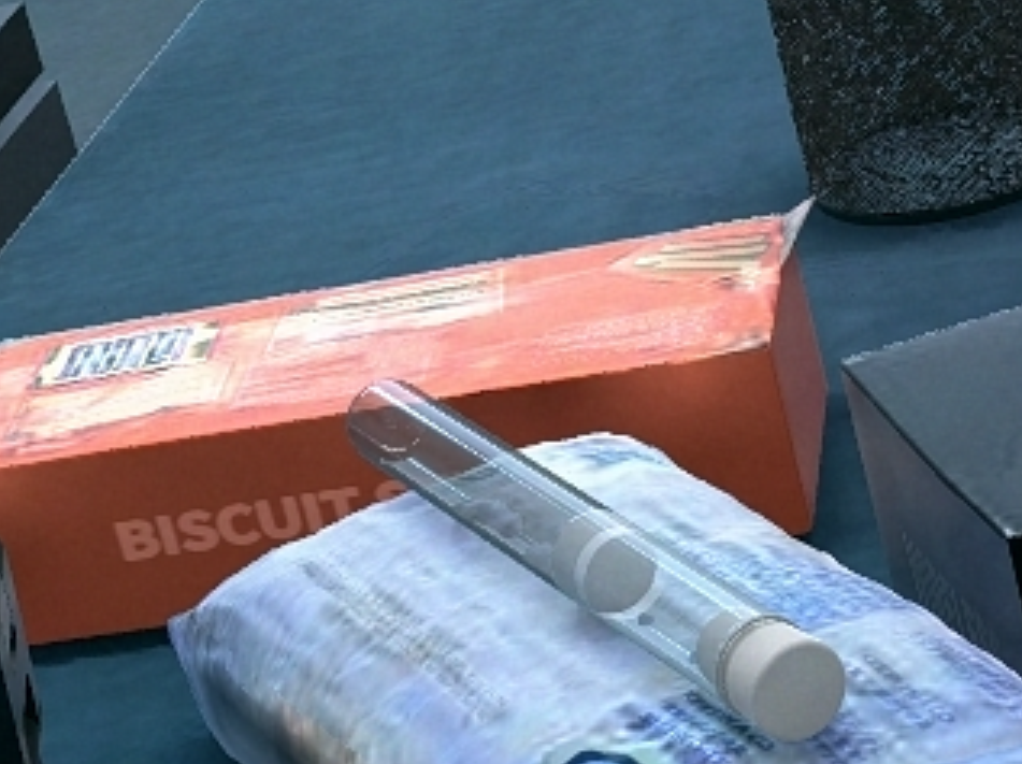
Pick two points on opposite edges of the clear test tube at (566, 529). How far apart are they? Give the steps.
Real size ~ 2.0 cm
Edges: (535, 575), (590, 496)
Size in the image = sqrt((590 - 535)**2 + (575 - 496)**2) = 96 px
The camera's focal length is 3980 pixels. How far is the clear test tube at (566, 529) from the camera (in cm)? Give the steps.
Depth = focal length * real size / size in the image = 3980 * 2.0 / 96 = 82.9 cm
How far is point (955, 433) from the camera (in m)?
0.802
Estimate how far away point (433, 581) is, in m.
0.845
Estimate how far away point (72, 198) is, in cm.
133.5
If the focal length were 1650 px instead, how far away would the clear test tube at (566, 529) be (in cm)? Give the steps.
Depth = focal length * real size / size in the image = 1650 * 2.0 / 96 = 34.4 cm
